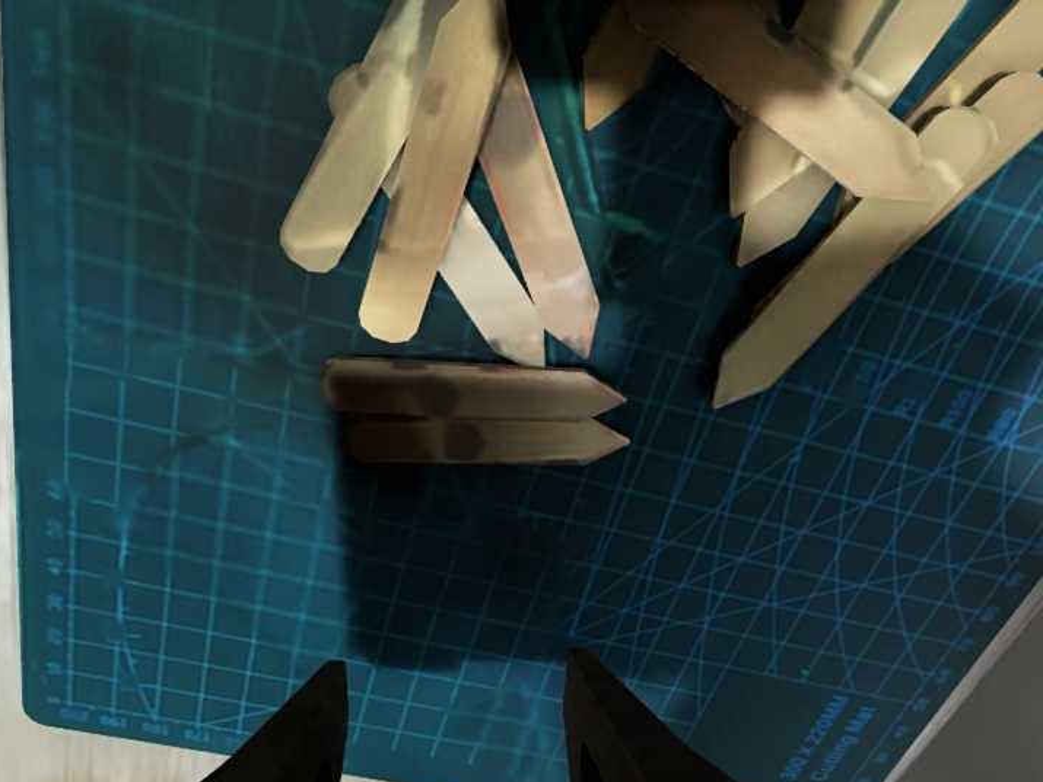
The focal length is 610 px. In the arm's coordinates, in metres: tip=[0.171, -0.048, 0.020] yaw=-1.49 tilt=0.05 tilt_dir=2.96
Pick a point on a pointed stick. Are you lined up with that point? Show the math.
Pointed stick: pixel (445, 432)
Where the gripper would land: (460, 562)
Offset right in the picture ≈ -0.003 m
Offset up in the picture ≈ 0.033 m
Picture right, in the arm's axes = (cos(yaw), sin(yaw)) = (cos(-1.49), sin(-1.49)) = (0.081, -0.997)
Picture up, in the arm's axes = (-sin(yaw), cos(yaw)) = (0.997, 0.081)
Move = offset right × picture right + offset up × picture up = -0.003 × (0.081, -0.997) + 0.033 × (0.997, 0.081) = (0.033, 0.006) m
Goal = tip + move = (0.171, -0.048) + (0.033, 0.006) = (0.204, -0.042) m
Distance to move = √(0.033² + 0.006²) = 0.034 m
Lined up (within 0.02 m)? 0.034 ≥ 0.02, so no
